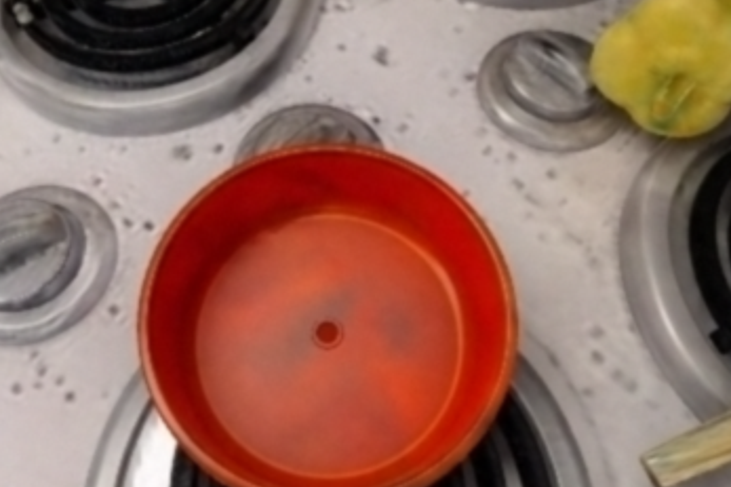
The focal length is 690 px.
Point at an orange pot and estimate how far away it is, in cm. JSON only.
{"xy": [314, 291], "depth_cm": 19.1}
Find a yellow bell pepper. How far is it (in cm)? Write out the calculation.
Position in the image: (713, 49)
Edge pixels: (639, 4), (730, 109)
Apparent span = √((730 - 639)² + (109 - 4)²) = 139 px
Real span ≈ 4.4 cm
Depth = focal length · real span / apparent span = 690 · 4.4 / 139 = 21.8 cm
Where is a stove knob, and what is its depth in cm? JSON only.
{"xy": [559, 95], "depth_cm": 23.8}
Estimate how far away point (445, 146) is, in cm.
24.2
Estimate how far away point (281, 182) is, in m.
0.194
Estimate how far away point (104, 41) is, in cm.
24.8
